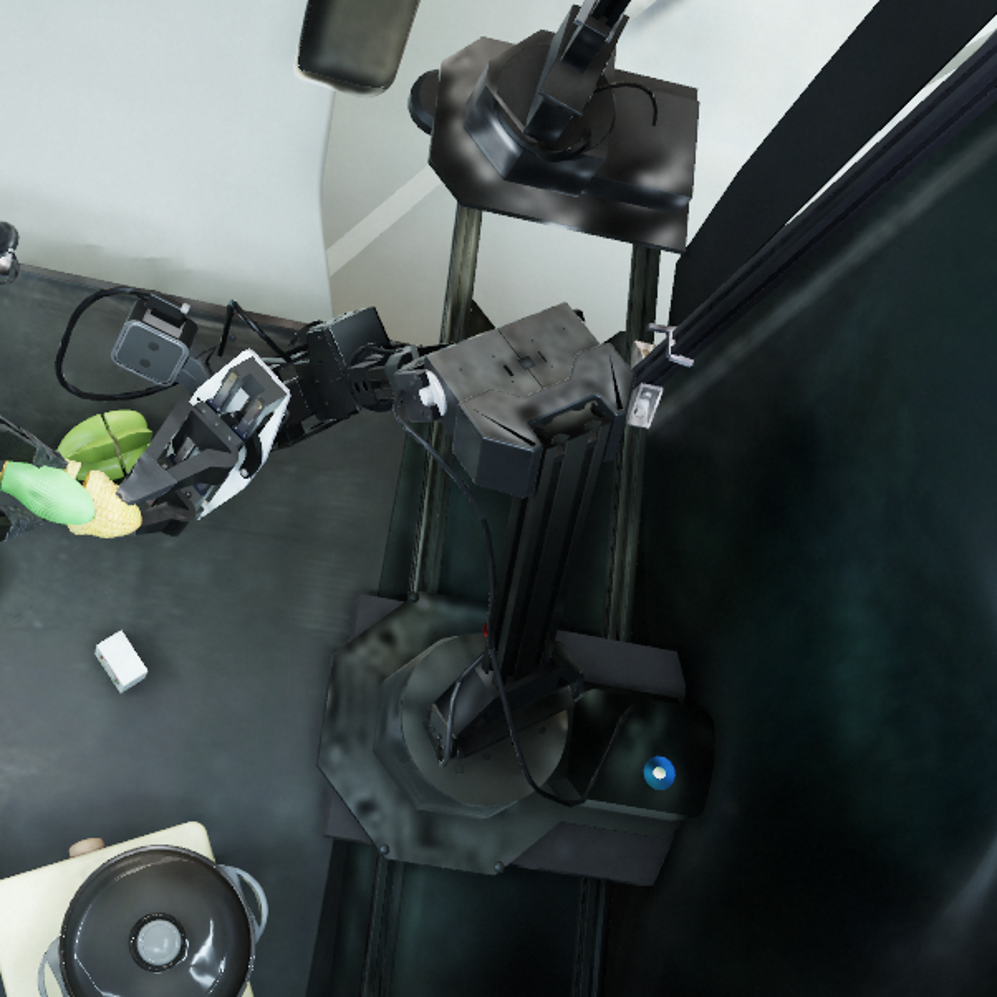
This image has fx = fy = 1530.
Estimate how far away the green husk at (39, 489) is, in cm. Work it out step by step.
Actual span ≈ 5.8 cm
Edges: (3, 477), (95, 508)
Apparent span = √((95 − 3)² + (508 − 477)²) = 97 px
Depth = focal length × actual span ÷ apparent span = 1530 × 5.8 ÷ 97 = 91.5 cm
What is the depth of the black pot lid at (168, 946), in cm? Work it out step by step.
Actual span ≈ 12.0 cm
Edges: (58, 946), (254, 946)
Apparent span = 254 − 58 = 196 px
Depth = focal length × actual span ÷ apparent span = 1530 × 12.0 ÷ 196 = 93.7 cm
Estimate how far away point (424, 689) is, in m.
1.081
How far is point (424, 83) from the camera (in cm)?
130.7
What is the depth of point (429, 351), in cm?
91.6
